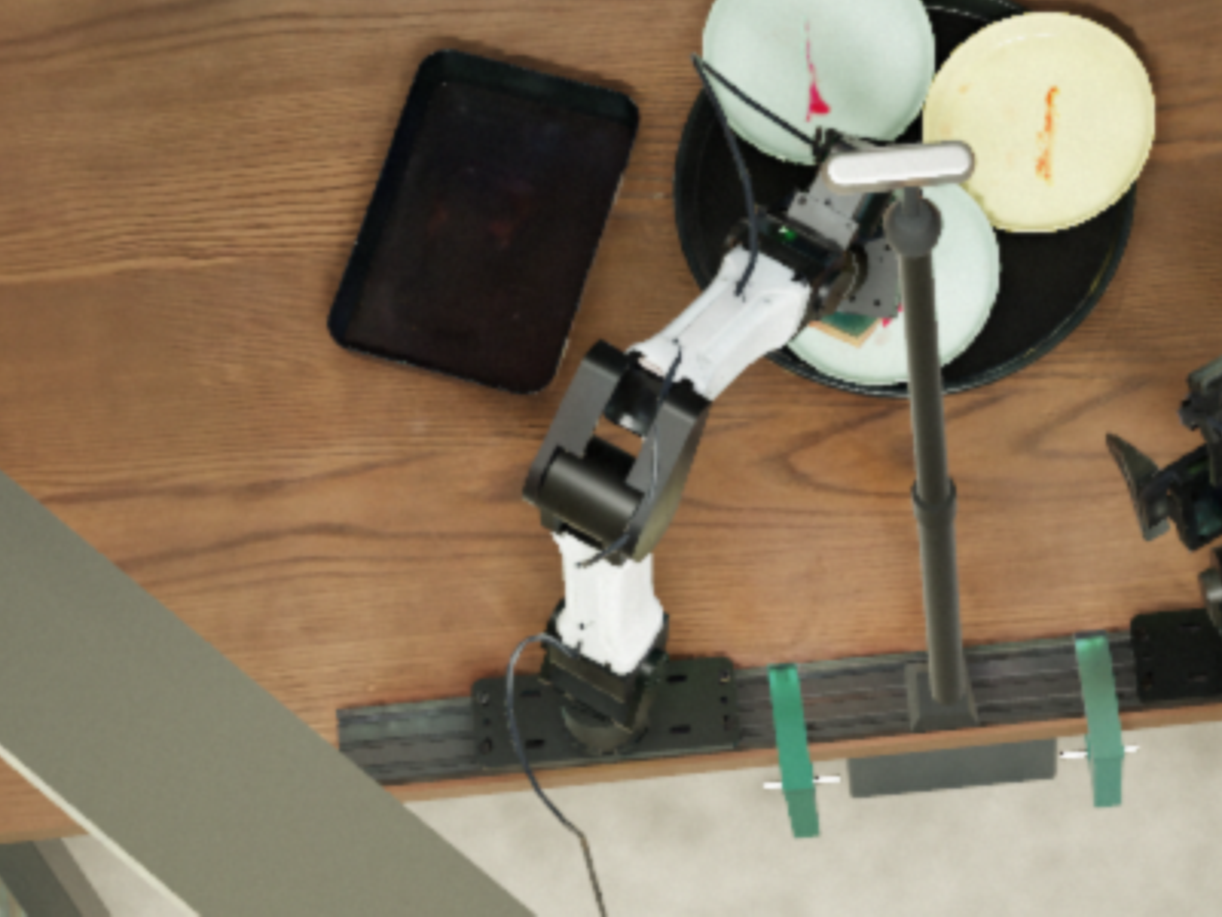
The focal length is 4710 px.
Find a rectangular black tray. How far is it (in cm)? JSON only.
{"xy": [490, 191], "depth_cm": 373.4}
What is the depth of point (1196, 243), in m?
3.681
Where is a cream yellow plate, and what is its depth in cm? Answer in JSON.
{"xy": [1095, 126], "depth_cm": 369.9}
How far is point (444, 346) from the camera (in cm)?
368.7
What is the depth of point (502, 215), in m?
3.725
